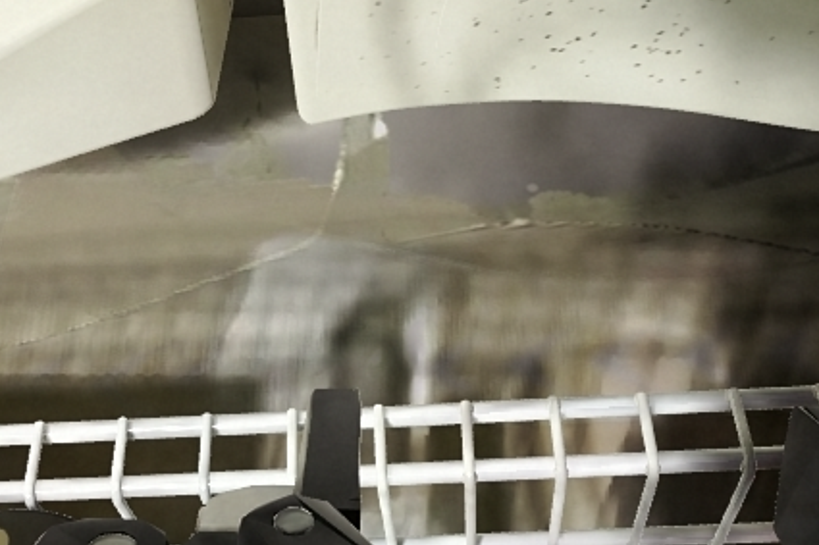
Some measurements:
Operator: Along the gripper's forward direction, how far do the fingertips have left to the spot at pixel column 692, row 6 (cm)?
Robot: 31.6
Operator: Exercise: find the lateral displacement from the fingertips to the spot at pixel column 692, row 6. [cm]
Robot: 11.1 right
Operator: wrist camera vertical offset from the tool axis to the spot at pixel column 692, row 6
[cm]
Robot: 4.6 up
